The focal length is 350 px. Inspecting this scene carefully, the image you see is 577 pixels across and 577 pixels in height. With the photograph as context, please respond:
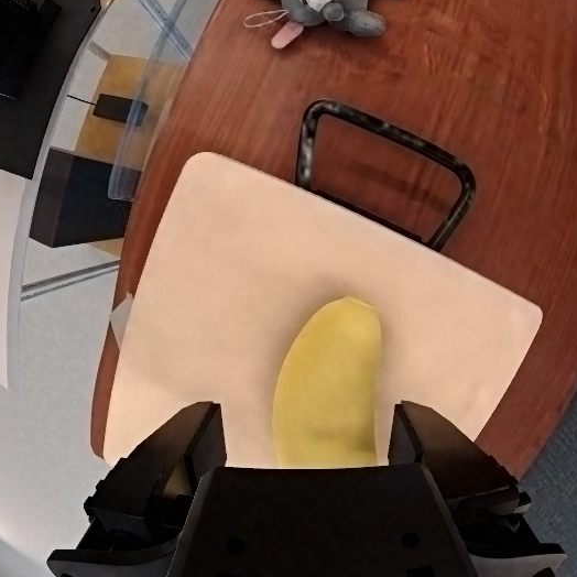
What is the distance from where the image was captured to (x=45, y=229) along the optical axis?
1.560 feet

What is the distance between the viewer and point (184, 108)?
0.655 ft

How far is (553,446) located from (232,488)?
0.342 metres

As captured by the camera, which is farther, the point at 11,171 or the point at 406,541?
the point at 11,171

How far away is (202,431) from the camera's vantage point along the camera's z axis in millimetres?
82

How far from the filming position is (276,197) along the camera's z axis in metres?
0.109

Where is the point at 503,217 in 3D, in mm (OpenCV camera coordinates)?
(148, -48, 202)

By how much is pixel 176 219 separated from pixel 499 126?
0.218m

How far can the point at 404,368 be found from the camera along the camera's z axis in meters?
0.120

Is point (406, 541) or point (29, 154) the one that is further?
point (29, 154)

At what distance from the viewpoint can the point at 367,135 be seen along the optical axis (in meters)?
0.198

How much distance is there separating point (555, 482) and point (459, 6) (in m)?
0.401

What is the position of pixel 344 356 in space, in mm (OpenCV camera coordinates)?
(15, 18, 91)

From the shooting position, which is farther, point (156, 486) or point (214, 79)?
point (214, 79)

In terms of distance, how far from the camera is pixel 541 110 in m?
0.183

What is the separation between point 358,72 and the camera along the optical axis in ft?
0.621

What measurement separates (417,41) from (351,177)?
0.371 feet
